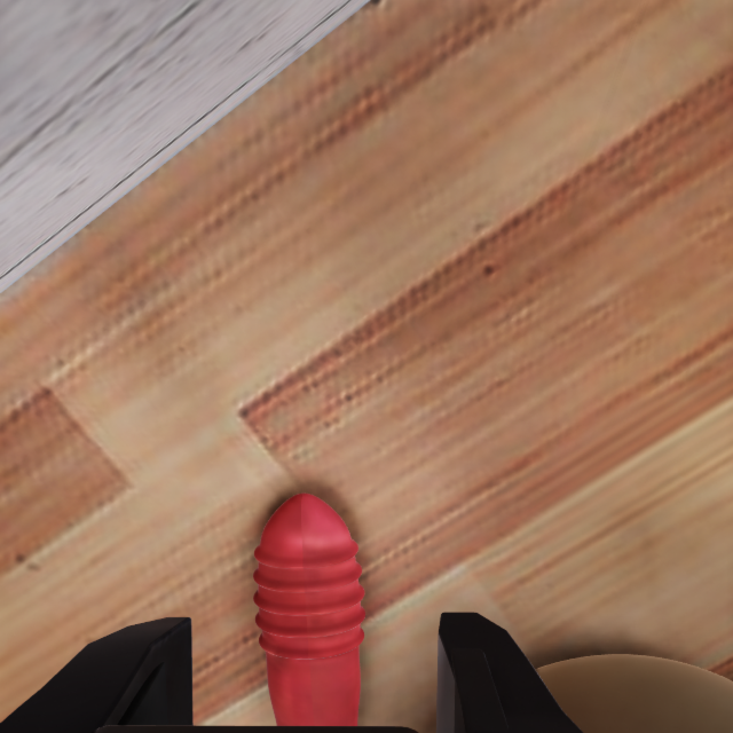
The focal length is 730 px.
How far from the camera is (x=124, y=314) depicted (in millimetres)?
157

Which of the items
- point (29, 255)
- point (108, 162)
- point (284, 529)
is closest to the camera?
point (108, 162)

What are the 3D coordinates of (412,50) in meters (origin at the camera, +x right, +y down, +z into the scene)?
(0.009, -0.061, 0.141)

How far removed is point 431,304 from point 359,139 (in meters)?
0.037

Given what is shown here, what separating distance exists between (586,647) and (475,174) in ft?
0.382

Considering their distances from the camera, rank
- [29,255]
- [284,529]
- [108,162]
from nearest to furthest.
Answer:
[108,162] < [29,255] < [284,529]

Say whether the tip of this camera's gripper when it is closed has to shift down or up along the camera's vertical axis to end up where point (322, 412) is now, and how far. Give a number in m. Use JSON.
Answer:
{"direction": "up", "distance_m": 0.045}

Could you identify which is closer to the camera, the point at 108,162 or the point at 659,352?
the point at 108,162

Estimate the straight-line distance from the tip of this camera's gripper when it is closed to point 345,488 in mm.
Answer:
50

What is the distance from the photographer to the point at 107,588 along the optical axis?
17.6cm

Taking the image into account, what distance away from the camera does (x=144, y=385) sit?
0.528ft

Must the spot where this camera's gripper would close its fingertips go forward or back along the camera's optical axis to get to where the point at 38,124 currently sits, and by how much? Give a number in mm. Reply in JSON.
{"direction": "back", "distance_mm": 48}

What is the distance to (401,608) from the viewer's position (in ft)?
0.577

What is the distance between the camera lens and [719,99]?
14.2cm

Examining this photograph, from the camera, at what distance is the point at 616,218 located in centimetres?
14.9

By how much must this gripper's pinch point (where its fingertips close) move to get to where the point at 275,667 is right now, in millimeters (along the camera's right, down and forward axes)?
(-11, 13, 40)

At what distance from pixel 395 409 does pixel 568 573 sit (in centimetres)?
5.8

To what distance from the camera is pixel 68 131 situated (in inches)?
3.43

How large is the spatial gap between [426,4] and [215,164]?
0.051m

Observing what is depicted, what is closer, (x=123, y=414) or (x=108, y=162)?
(x=108, y=162)

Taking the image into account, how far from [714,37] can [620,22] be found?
1.8 centimetres

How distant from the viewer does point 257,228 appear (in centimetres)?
15.1

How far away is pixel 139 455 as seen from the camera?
0.544 feet

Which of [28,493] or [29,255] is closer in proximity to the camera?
[29,255]

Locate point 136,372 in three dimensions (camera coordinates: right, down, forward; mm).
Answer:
(-51, 1, 160)

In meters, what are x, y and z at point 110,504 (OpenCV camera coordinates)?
(-0.060, 0.032, 0.169)

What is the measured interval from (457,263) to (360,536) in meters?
0.067
